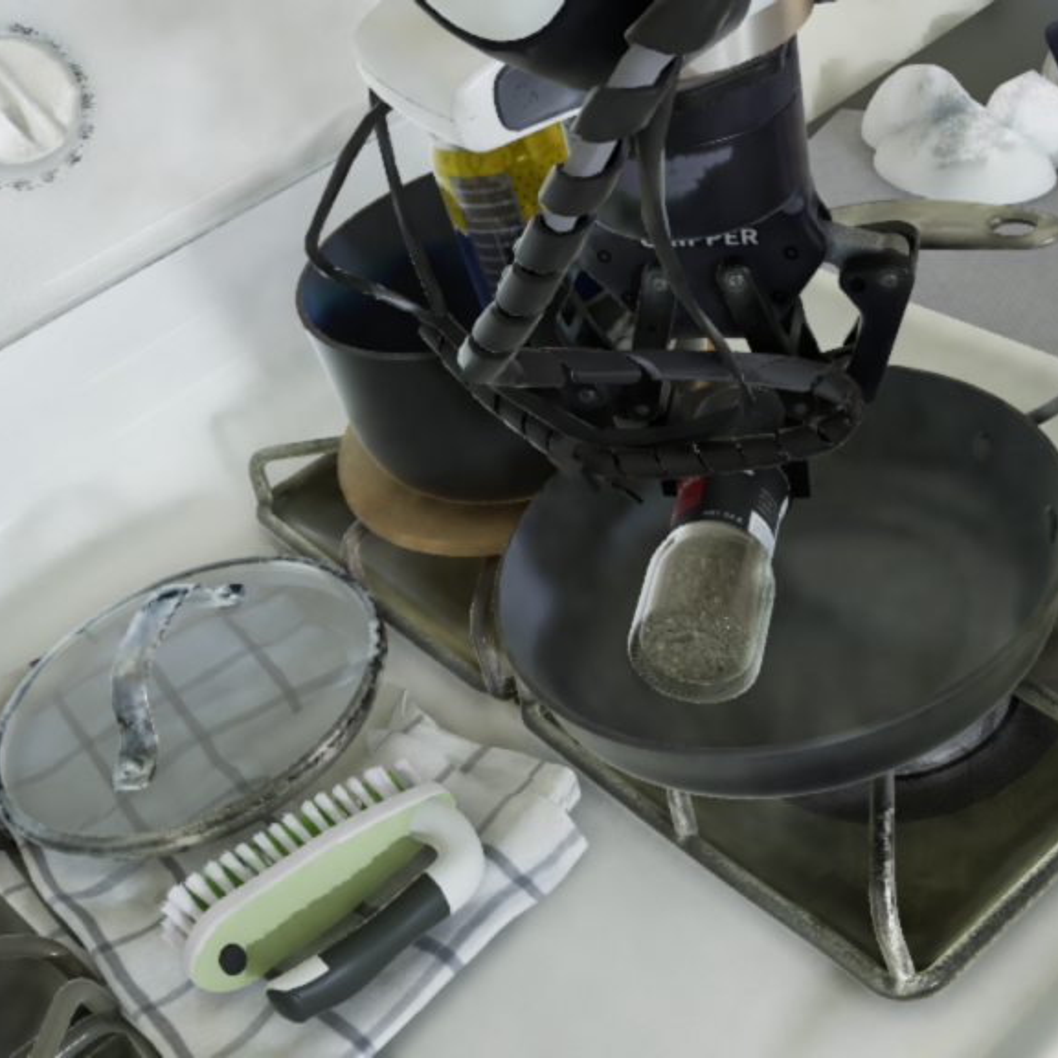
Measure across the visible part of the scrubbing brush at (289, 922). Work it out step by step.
Physical size ~ 10.4 cm
Edges: (196, 985), (458, 810)
Size in the image = sqrt((458 - 196)**2 + (985 - 810)**2) = 315 px
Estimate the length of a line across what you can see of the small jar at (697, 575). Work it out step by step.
Physical size ~ 4.3 cm
Edges: (648, 566), (774, 591)
Size in the image = sqrt((774 - 648)**2 + (591 - 566)**2) = 128 px
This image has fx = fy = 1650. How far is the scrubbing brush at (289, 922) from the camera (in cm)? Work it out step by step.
Depth = focal length * physical size / size in the image = 1650 * 10.4 / 315 = 54.5 cm
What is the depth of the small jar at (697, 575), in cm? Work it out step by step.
Depth = focal length * physical size / size in the image = 1650 * 4.3 / 128 = 55.4 cm
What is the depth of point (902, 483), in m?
0.645
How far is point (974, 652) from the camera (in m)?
0.571
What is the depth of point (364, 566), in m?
0.764
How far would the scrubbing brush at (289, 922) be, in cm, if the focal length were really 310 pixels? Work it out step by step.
Depth = focal length * physical size / size in the image = 310 * 10.4 / 315 = 10.2 cm
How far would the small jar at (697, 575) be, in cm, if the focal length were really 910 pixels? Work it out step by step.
Depth = focal length * physical size / size in the image = 910 * 4.3 / 128 = 30.6 cm
